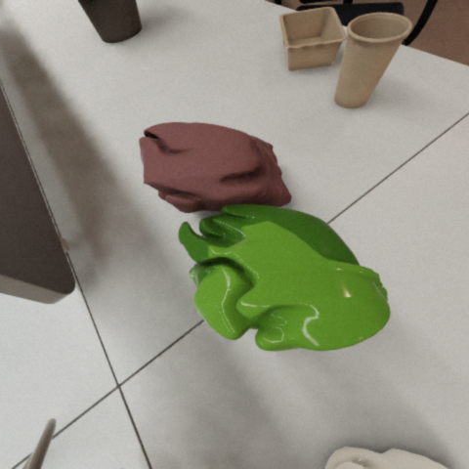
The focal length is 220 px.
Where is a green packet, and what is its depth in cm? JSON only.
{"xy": [306, 272], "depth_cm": 14.2}
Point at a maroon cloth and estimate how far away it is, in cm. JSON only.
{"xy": [202, 184], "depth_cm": 19.0}
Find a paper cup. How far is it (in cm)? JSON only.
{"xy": [385, 39], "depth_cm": 27.8}
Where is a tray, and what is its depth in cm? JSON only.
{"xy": [303, 45], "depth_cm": 39.4}
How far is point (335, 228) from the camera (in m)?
0.28
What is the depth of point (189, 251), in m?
0.19
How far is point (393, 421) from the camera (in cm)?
18.9
